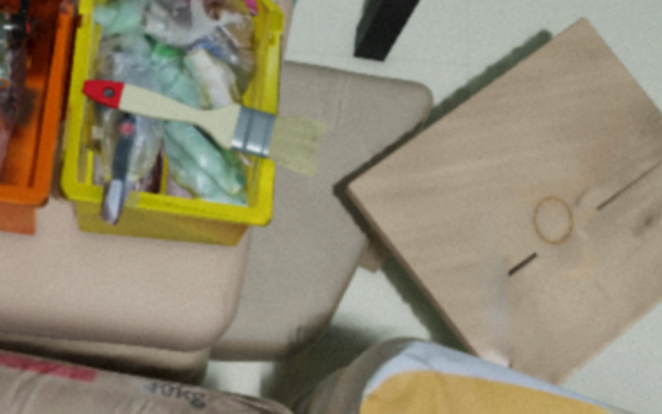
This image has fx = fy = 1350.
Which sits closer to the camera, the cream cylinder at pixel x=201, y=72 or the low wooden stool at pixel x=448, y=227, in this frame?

The cream cylinder

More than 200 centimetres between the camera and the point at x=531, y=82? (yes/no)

No

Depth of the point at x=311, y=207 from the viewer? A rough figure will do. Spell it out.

One hundred sixty-one centimetres

